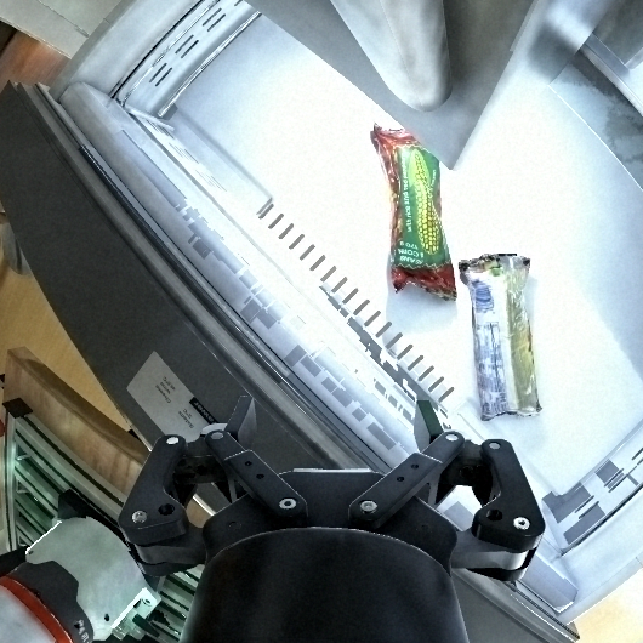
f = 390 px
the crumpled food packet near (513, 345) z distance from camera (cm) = 32.8
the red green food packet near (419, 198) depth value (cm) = 32.6
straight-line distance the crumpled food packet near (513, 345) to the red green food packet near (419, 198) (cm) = 15.9
